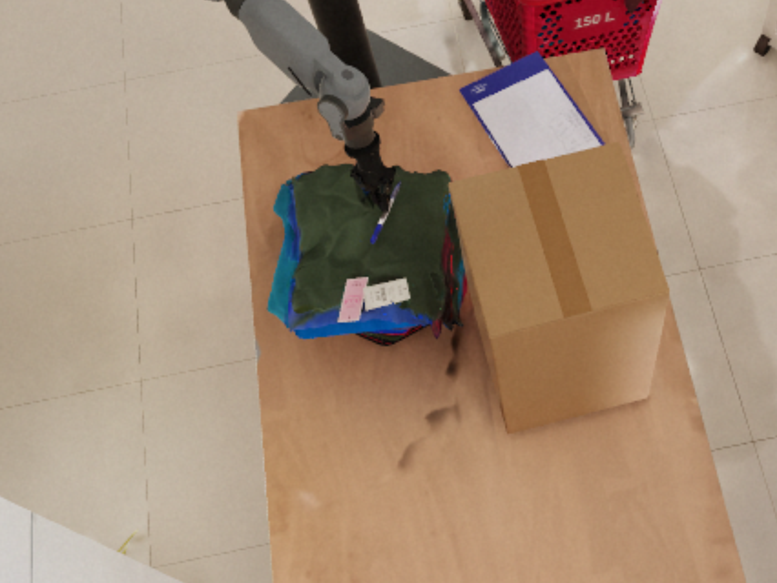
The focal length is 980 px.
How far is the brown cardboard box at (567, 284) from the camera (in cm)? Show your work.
Physical size ≈ 33.2 cm
Endpoints: (474, 309), (660, 261)
Apparent size = √((660 - 474)² + (309 - 261)²) = 192 px
Distance = focal length × physical size / apparent size = 980 × 33.2 / 192 = 169.5 cm
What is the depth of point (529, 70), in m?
2.507
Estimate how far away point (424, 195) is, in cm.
216.7
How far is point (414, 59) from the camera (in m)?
3.214
